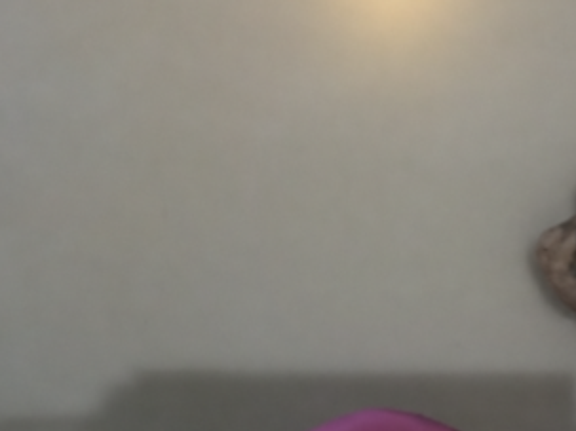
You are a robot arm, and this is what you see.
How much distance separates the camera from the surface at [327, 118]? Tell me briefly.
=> Around 205 millimetres.
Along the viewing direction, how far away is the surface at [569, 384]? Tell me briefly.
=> Around 202 millimetres.
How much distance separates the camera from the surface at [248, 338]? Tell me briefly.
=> It's 226 millimetres away.
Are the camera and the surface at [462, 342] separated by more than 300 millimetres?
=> No.
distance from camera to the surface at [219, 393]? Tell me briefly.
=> Roughly 232 millimetres.
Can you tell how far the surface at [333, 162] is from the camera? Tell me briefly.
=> About 208 millimetres.
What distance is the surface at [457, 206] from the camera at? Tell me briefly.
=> Estimated at 200 millimetres.
